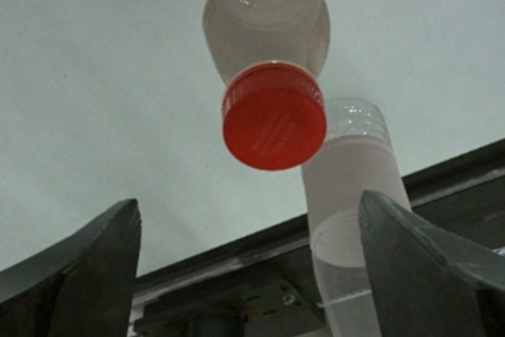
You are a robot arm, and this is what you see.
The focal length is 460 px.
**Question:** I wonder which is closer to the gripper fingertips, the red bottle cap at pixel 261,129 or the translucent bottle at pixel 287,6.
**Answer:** the red bottle cap

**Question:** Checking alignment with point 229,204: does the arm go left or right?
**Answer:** left

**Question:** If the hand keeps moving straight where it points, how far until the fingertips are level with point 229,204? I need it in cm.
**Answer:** 15.0 centimetres

